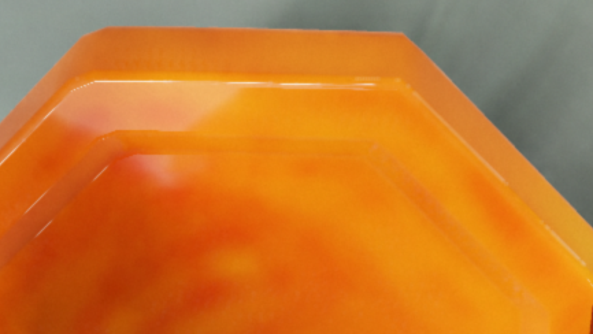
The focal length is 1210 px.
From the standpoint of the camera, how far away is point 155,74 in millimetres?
89

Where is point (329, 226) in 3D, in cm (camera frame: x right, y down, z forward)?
(0.3, 0.5, 9.5)

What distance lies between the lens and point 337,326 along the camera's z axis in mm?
99

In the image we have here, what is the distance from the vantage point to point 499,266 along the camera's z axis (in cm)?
9.4

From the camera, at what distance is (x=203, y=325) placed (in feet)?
0.325

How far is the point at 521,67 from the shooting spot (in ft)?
0.520

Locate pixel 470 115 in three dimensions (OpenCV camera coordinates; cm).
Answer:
(1.4, -0.4, 9.4)

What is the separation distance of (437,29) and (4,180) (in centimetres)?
7.8

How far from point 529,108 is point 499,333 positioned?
0.068 metres

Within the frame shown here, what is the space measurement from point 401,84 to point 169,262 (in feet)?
0.079

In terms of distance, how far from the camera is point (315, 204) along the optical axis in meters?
0.094

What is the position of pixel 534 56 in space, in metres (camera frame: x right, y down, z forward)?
(0.031, -0.014, 0.158)

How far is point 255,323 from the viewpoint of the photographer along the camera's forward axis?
0.099 metres

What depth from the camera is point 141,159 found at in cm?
9.3

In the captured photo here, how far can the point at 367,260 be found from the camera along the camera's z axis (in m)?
0.096

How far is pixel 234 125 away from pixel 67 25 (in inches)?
2.97
